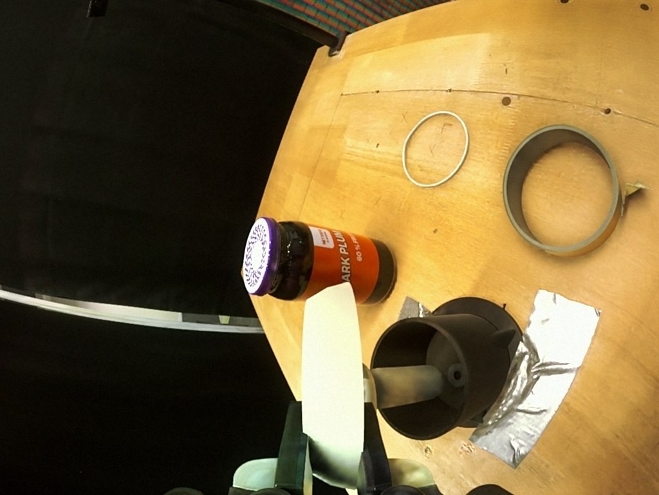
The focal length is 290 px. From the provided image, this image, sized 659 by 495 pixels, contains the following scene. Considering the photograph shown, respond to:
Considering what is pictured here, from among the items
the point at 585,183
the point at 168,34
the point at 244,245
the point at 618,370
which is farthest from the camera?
the point at 244,245

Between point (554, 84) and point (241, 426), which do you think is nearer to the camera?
point (554, 84)

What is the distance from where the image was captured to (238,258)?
73.5cm

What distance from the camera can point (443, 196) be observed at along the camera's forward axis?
23.8cm

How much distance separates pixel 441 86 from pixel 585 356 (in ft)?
0.902

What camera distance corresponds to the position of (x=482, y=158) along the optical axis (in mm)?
206

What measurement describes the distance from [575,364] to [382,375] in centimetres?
12.8

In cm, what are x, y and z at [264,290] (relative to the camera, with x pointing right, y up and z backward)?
(-5.0, -3.3, -21.5)

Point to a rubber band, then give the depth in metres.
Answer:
(405, 149), 0.281 metres

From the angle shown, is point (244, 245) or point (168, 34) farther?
point (244, 245)

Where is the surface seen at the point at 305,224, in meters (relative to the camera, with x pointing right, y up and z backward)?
(-0.020, 0.019, -0.237)

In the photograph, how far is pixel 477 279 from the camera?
0.199 m

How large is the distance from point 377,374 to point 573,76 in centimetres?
25.2

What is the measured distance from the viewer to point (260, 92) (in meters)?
0.589

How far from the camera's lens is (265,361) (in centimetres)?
77.9

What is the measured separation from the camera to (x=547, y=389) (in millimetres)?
132

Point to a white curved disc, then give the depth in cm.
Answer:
(329,414), 6.8 cm

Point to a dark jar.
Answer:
(354, 263)

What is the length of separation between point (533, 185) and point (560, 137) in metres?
0.042

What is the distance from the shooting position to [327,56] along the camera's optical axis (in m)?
0.503
